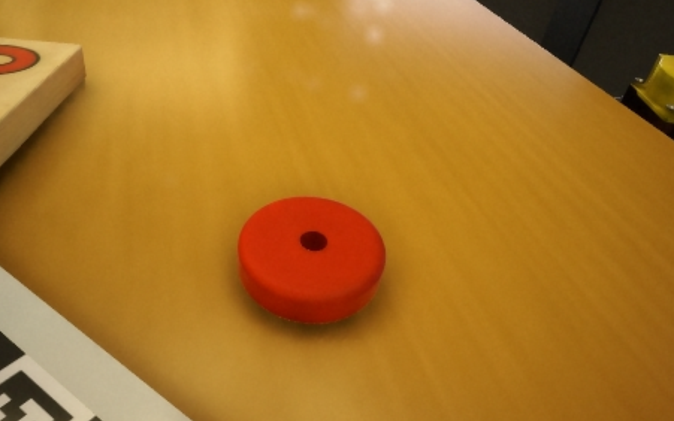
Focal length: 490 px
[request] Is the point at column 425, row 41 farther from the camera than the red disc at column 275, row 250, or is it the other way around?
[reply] the point at column 425, row 41
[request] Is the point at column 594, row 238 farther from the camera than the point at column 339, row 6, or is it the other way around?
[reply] the point at column 339, row 6
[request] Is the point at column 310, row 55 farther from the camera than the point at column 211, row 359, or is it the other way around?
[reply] the point at column 310, row 55
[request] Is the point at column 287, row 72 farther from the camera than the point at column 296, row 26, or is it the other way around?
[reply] the point at column 296, row 26
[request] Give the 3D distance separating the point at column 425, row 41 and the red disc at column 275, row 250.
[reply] approximately 18.8 cm
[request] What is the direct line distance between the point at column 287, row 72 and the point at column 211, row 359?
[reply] approximately 14.2 cm
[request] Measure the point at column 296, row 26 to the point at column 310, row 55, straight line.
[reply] approximately 3.6 cm
